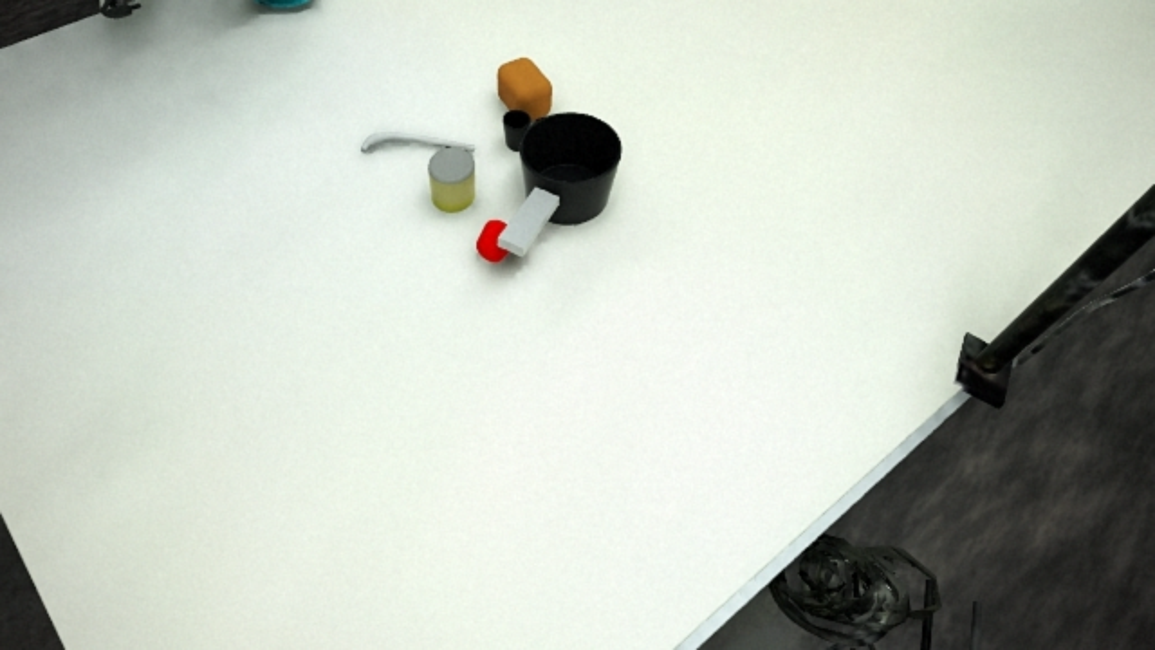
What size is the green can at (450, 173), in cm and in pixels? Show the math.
True size ≈ 6.3 cm
Edge pixels: (449, 148), (454, 213)
Apparent size = √((454 - 449)² + (213 - 148)²) = 65 px
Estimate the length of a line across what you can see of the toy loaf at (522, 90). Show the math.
True size ≈ 5.4 cm
Edge pixels: (505, 105), (543, 73)
Apparent size = √((543 - 505)² + (105 - 73)²) = 50 px
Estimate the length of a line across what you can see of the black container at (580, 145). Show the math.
True size ≈ 8.9 cm
Edge pixels: (523, 178), (609, 197)
Apparent size = √((609 - 523)² + (197 - 178)²) = 88 px
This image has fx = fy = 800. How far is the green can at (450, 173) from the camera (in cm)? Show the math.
Distance from the camera = focal length · true size / apparent size = 800 · 6.3 / 65 = 77.5 cm
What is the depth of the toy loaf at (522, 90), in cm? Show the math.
Distance from the camera = focal length · true size / apparent size = 800 · 5.4 / 50 = 86.4 cm
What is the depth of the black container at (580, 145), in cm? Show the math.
Distance from the camera = focal length · true size / apparent size = 800 · 8.9 / 88 = 80.9 cm
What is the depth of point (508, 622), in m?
0.605
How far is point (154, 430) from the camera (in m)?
0.667
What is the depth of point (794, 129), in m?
0.907
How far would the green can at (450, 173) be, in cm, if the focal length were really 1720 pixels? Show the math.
Distance from the camera = focal length · true size / apparent size = 1720 · 6.3 / 65 = 166.7 cm
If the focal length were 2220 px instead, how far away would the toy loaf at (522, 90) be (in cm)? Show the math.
Distance from the camera = focal length · true size / apparent size = 2220 · 5.4 / 50 = 239.8 cm
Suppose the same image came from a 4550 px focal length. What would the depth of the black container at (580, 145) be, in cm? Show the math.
Distance from the camera = focal length · true size / apparent size = 4550 · 8.9 / 88 = 460.2 cm
